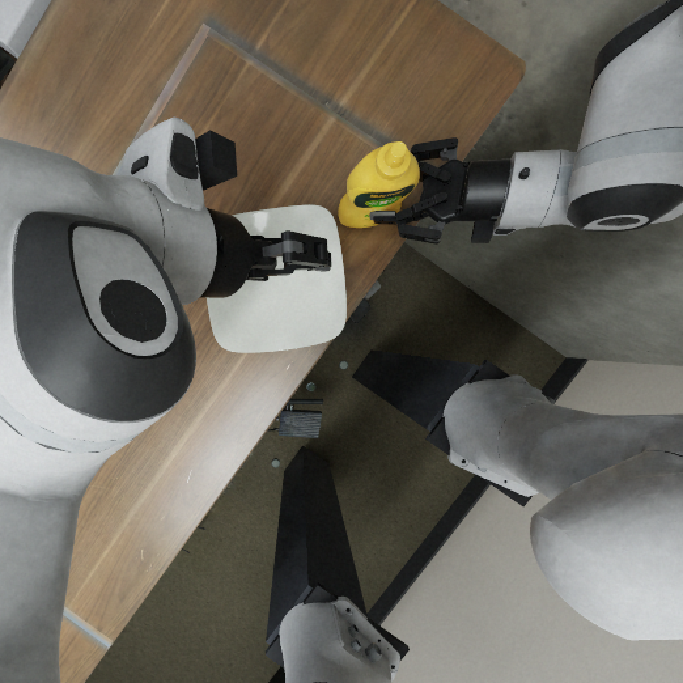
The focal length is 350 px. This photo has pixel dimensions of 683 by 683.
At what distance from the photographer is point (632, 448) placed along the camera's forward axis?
0.388 m

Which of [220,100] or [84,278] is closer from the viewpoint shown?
[84,278]

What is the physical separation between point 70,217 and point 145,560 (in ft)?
2.242

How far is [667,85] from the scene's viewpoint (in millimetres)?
372

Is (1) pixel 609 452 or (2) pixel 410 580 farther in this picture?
(2) pixel 410 580

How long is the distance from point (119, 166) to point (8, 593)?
2.144 feet

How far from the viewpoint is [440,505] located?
1563mm

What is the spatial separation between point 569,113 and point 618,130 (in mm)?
391

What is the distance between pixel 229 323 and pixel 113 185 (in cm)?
33.5

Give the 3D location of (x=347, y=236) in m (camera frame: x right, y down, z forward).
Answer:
(-0.004, -0.177, 0.629)

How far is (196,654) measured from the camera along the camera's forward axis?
1411 millimetres

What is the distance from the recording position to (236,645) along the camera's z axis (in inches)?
56.57

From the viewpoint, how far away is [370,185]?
483 mm

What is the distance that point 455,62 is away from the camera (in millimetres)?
653

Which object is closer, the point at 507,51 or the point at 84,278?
the point at 84,278

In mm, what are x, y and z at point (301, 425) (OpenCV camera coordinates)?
(-149, 279, 1115)

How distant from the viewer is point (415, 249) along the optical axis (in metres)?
1.540
